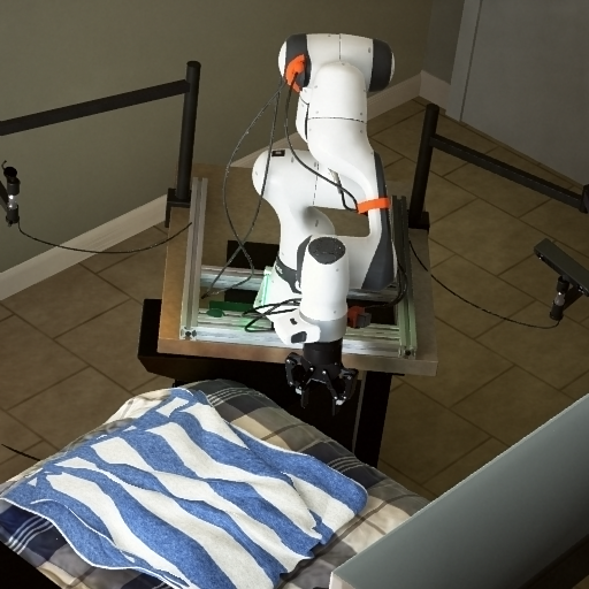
Between the surface at (x=339, y=269) and the surface at (x=99, y=79), the one closer to the camera is the surface at (x=339, y=269).
Between the surface at (x=303, y=64) and the surface at (x=514, y=499), the one closer to the camera is the surface at (x=514, y=499).
Between the surface at (x=232, y=444) and the surface at (x=68, y=145), the one closer to the camera is the surface at (x=232, y=444).
Measured point to point, the surface at (x=232, y=444) and the surface at (x=339, y=269) are two feet apart.
The surface at (x=418, y=518) appears at a camera distance of six feet.
Between the surface at (x=303, y=64) and the surface at (x=99, y=79), the distance is six feet.
The Euclidean distance from the surface at (x=418, y=518) to the surface at (x=68, y=145) measures twelve feet.
